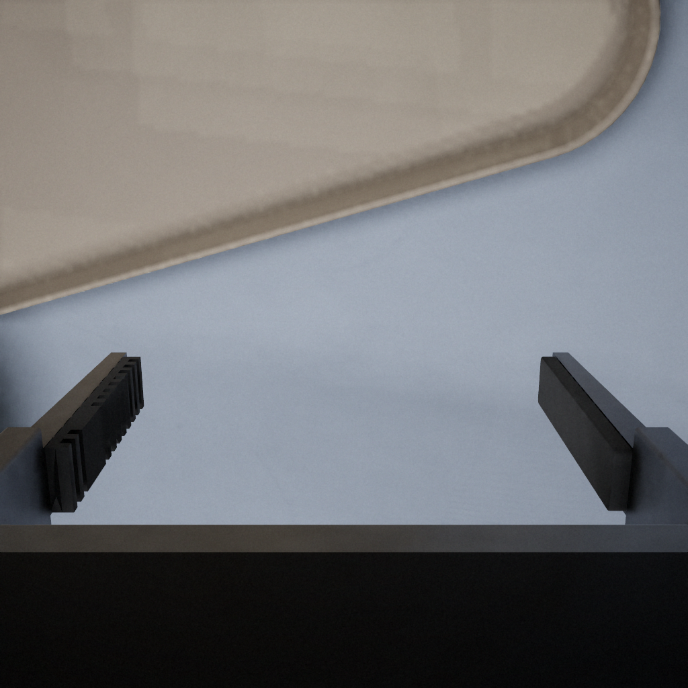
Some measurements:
The spot at [529, 3] sits 22.6 cm from the camera.
Depth-wise, of the spot at [131, 545] and the spot at [271, 523], the nearer is the spot at [131, 545].
Relative to the camera, the spot at [616, 527] sits at a depth of 8.2 cm.
The spot at [506, 164] has a depth from the camera of 23.8 cm.
Straight-line distance, the spot at [271, 523] to the spot at [616, 527]: 27.9 cm.
Straight-line distance, the spot at [215, 504] to the spot at [529, 3]: 22.7 cm.
The spot at [237, 489] appears at a camera distance of 34.1 cm.
